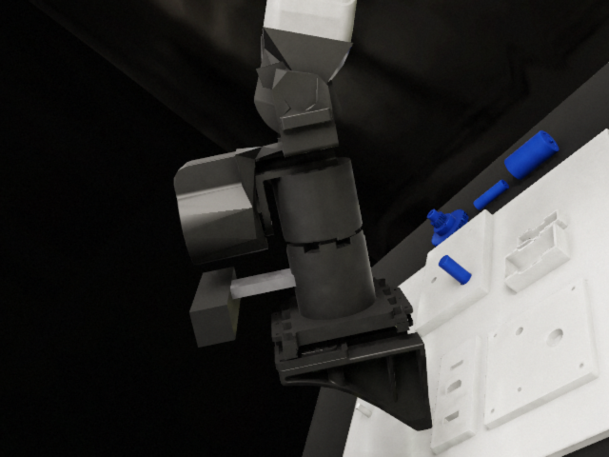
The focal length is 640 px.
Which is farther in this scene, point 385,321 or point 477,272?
point 477,272

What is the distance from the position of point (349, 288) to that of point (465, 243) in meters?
0.39

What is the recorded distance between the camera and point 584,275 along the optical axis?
0.57 meters

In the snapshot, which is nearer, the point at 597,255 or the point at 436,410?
the point at 597,255

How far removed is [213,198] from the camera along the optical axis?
1.383 ft

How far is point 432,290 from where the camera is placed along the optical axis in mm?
775

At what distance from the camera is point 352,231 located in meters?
0.43

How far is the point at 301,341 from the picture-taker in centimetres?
43.2

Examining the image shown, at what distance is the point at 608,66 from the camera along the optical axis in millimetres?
819

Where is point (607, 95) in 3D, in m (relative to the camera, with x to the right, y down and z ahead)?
(0.365, -0.160, 0.768)

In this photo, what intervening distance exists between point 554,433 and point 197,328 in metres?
0.28

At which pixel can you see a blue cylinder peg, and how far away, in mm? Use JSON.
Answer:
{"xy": [448, 266], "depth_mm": 708}

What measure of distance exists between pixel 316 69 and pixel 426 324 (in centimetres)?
41.8

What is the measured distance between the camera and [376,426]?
0.70m

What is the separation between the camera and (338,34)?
1.302ft

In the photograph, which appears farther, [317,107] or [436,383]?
[436,383]

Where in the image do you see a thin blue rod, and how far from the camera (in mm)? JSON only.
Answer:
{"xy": [483, 200], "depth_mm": 845}

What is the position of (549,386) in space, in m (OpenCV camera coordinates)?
(0.192, 0.123, 0.500)

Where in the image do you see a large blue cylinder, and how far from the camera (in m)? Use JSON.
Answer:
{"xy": [534, 158], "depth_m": 0.782}

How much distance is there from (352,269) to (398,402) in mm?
106
